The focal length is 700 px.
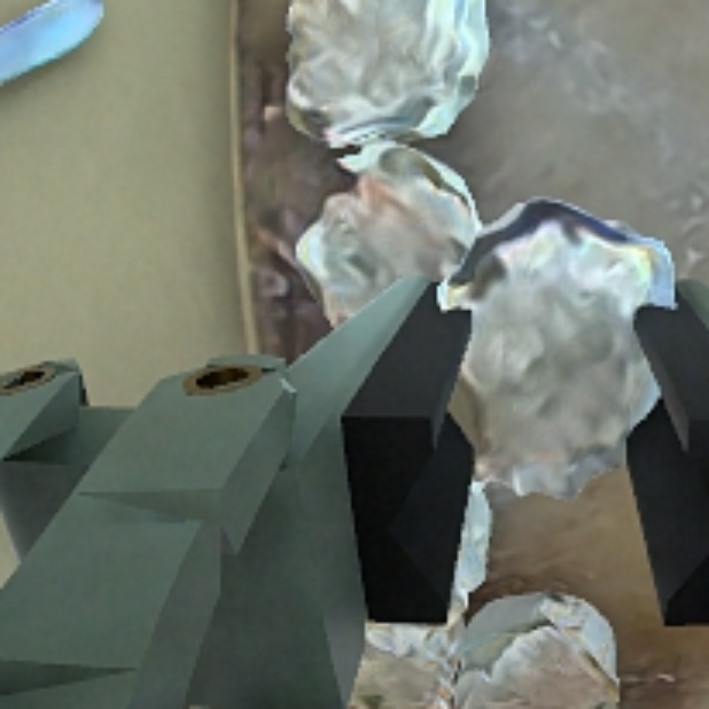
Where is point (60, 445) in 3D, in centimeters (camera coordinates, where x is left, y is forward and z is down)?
(2.4, 5.4, 0.7)

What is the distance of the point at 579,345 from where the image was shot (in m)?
0.09

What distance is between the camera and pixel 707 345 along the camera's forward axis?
0.07 meters

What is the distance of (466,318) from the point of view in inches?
3.21

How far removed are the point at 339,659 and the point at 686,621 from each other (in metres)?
0.03

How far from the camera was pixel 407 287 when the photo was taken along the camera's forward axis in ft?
0.31

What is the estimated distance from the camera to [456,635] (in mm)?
152

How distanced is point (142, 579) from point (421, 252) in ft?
0.32

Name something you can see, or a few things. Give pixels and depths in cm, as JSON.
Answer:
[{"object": "dumpling", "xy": [573, 277], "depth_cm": 8.4}, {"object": "light blue spoon", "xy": [1, 53], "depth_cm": 15.7}]

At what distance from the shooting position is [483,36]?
0.387ft

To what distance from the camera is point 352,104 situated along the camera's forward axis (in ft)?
0.39

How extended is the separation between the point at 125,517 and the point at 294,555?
1.7 centimetres

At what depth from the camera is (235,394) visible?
0.05 m

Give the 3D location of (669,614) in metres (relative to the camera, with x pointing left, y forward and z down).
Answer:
(-0.028, 0.056, 0.024)
